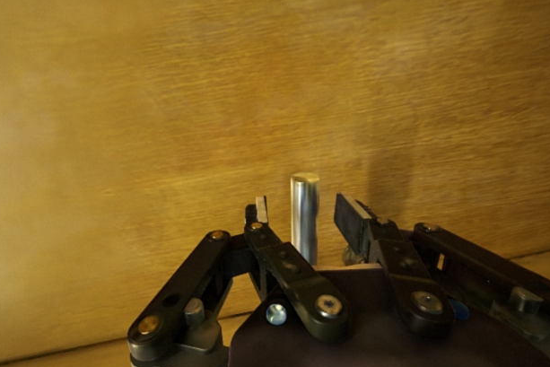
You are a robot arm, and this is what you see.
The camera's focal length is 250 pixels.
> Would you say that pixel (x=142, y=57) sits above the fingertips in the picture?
Yes.
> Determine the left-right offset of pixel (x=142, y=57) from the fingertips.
Left 103 millimetres.
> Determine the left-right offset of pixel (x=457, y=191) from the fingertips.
Right 165 millimetres.
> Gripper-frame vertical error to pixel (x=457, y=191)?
Down 18 millimetres.
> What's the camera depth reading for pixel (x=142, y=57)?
164 millimetres.
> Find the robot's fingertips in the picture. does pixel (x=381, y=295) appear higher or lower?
Lower.
